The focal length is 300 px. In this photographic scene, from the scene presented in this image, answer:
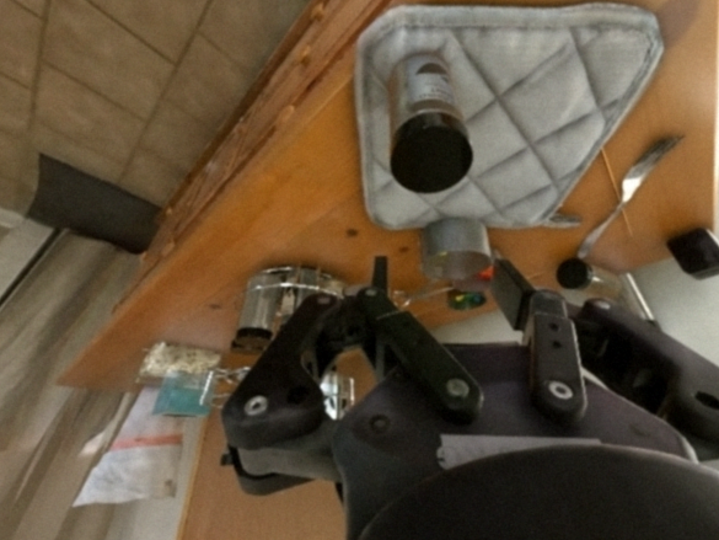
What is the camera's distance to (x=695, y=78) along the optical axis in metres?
0.187

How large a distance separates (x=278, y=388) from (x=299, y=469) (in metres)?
0.019

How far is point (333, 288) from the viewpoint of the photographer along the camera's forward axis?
429 millimetres

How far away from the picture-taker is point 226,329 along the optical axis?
2.228 ft

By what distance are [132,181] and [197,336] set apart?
1.212 meters

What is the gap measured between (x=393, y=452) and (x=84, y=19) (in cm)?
144.7

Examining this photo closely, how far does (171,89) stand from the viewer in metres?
1.109

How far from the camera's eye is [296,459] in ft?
0.248

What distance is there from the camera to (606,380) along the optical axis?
106mm

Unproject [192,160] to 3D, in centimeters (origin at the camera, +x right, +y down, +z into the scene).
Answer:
(-72.6, -49.9, 138.4)

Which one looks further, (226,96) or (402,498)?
(226,96)

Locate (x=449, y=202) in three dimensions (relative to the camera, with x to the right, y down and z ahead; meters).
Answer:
(0.097, -0.073, 0.298)

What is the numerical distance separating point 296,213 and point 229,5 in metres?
0.942

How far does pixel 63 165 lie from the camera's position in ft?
4.763

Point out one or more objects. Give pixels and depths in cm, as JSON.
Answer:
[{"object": "glass jar", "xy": [418, 91], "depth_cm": 15.4}, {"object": "clear box", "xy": [196, 359], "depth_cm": 77.9}, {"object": "grey pot holder", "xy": [561, 102], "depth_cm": 19.9}, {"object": "silver spice stand", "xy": [278, 272], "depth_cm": 44.6}, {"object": "large steel measuring cup", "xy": [472, 254], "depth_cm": 36.7}]

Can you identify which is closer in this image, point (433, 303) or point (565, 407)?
point (565, 407)

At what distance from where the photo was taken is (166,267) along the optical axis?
46.4 cm

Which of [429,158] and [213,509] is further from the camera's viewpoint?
[213,509]
